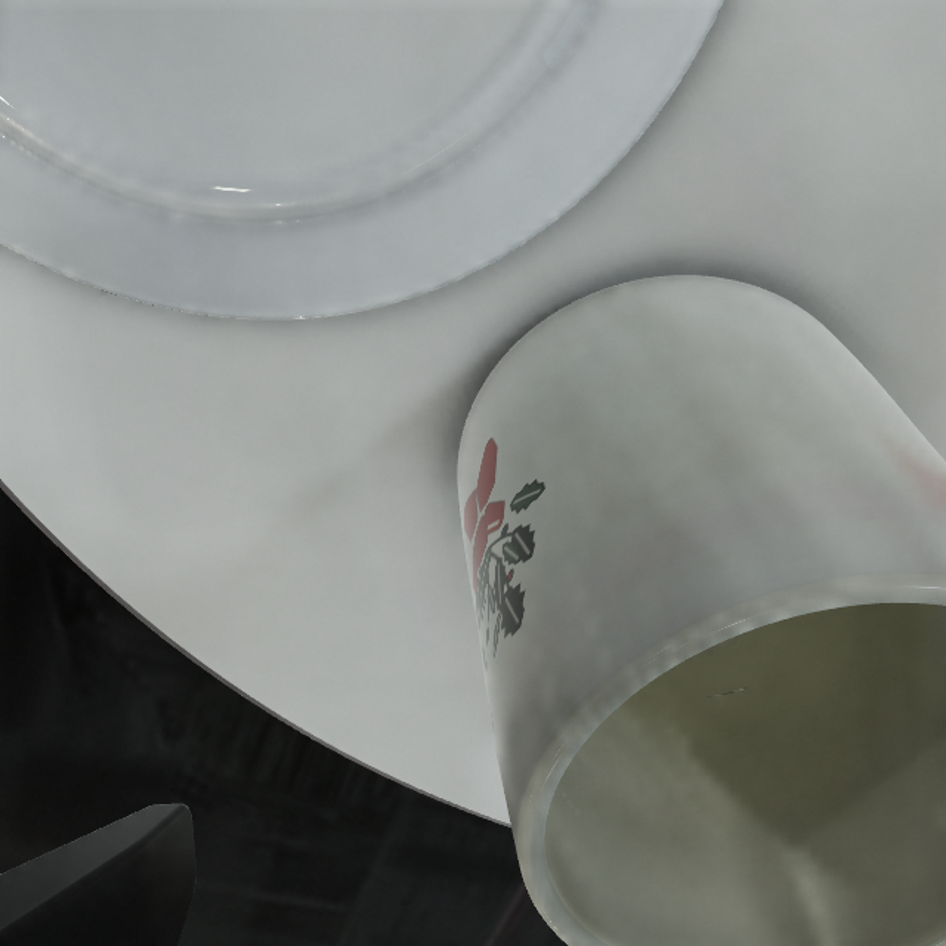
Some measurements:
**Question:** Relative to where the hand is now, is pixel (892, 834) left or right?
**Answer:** Right.

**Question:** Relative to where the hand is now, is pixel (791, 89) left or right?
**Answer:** Right.

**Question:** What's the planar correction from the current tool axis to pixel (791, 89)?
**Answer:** 5.0 centimetres right, then 10.8 centimetres up.

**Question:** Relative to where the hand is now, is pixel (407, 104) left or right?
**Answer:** Left.

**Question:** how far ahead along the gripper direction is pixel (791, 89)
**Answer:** 9.0 centimetres.

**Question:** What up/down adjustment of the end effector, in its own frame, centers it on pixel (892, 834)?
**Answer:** 3.1 centimetres down.

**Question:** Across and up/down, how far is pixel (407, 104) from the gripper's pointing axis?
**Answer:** 2.4 centimetres left, then 10.1 centimetres up.

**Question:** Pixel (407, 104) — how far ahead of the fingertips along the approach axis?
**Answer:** 7.4 centimetres.

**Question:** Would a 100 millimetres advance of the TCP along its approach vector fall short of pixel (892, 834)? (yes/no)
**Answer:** No.

